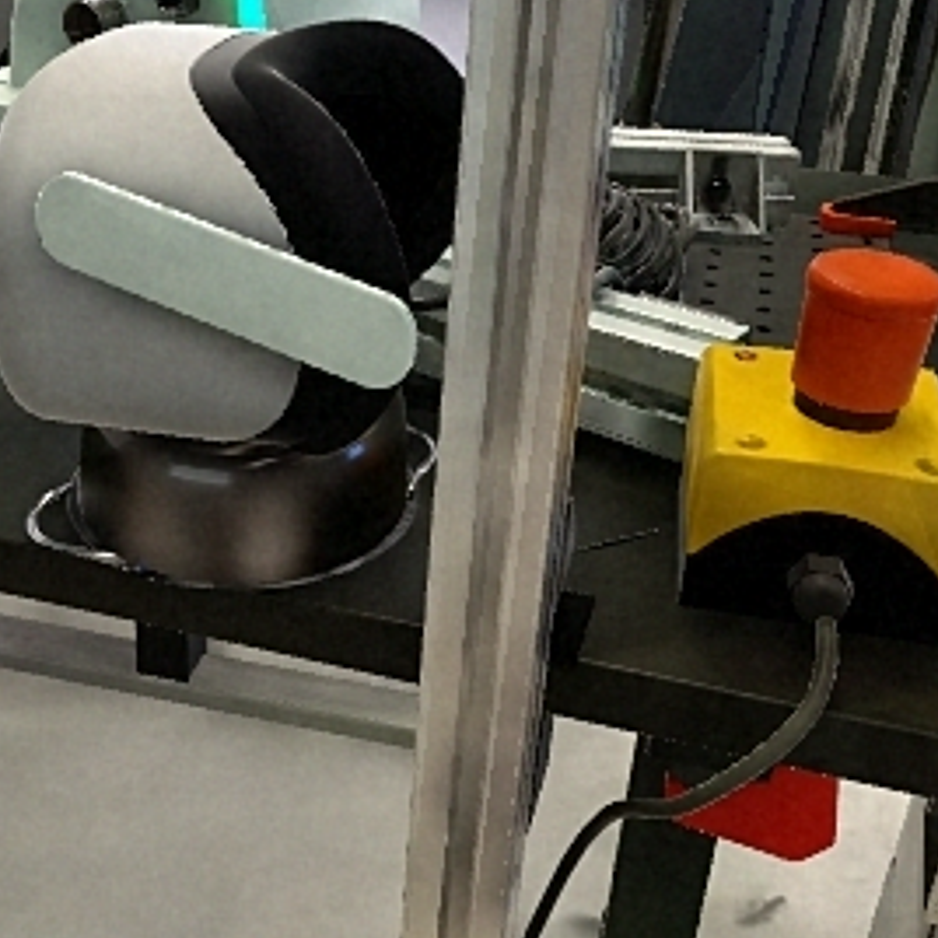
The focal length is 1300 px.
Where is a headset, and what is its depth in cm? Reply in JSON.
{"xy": [113, 190], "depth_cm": 30.6}
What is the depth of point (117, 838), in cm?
125.9
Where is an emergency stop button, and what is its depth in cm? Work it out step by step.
Pixel: (838, 425)
Edge pixels: (807, 626), (866, 249)
Size in pixels = √((866 − 807)² + (626 − 249)²) = 382 px
Actual size ≈ 10.7 cm
Depth = focal length × actual size / size in pixels = 1300 × 10.7 / 382 = 36.4 cm
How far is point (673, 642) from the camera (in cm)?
37.1
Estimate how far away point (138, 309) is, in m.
0.321
